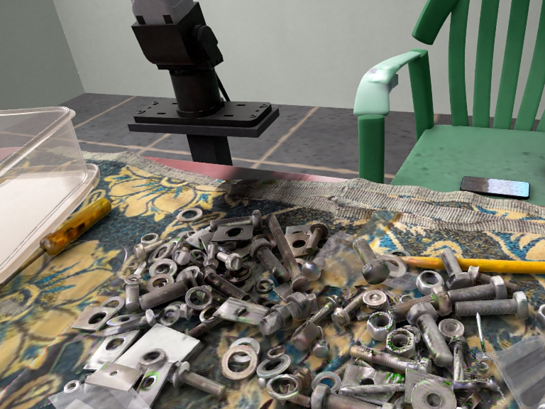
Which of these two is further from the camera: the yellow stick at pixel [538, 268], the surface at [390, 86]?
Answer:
The surface at [390, 86].
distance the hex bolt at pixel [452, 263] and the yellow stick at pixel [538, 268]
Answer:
About 6.3 centimetres.
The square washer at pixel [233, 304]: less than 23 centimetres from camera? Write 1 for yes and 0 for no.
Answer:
0
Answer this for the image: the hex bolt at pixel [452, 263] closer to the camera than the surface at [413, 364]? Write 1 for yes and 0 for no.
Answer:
0
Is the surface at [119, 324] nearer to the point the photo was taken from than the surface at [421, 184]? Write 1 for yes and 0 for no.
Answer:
1
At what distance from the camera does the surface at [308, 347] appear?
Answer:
About 31.2 centimetres.
